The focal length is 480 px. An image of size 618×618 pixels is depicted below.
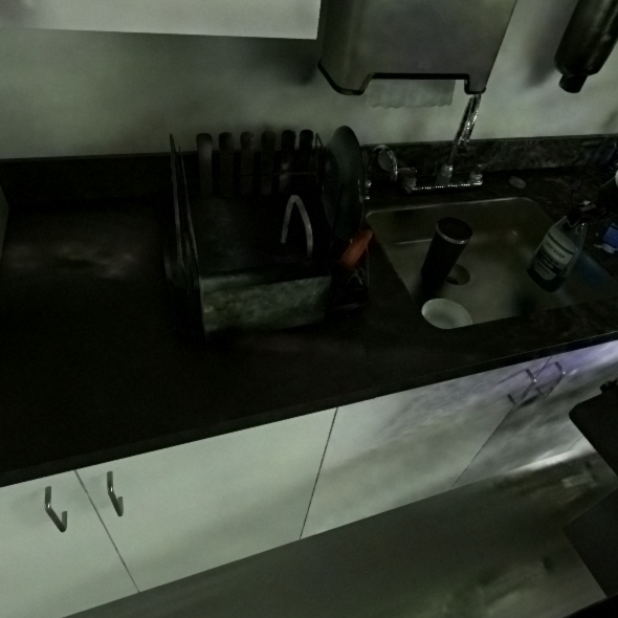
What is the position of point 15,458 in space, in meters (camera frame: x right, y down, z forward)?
(-0.397, 0.201, 0.698)

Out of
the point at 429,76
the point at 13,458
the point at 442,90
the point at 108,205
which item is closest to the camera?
the point at 13,458

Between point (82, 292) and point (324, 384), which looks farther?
point (82, 292)

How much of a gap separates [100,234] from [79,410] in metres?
0.41

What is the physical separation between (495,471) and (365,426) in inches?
31.61

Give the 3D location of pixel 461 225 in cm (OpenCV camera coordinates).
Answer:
(37.9, -20.7, 116.6)

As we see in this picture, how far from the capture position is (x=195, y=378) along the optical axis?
0.81 m

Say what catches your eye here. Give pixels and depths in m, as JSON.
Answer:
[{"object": "round plate", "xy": [343, 141], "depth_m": 0.821}, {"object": "black dish rack", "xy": [211, 260], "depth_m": 0.986}, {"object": "dark container", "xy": [444, 255], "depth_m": 1.150}, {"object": "clear soap bottle", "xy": [561, 245], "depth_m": 1.103}, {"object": "faucet spout", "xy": [463, 135], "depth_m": 1.015}]

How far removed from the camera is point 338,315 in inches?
36.58

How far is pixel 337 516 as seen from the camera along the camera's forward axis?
1348 mm

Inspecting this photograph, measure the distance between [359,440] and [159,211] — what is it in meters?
0.64

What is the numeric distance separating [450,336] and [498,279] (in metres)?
0.44

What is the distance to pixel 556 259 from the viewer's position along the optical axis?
1127 mm

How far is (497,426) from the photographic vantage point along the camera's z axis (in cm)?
121.9

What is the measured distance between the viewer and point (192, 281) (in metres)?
0.86

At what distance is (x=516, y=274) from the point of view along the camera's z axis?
1.29 meters

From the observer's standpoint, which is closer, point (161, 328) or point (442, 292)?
point (161, 328)

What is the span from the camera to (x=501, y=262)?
1.32 m
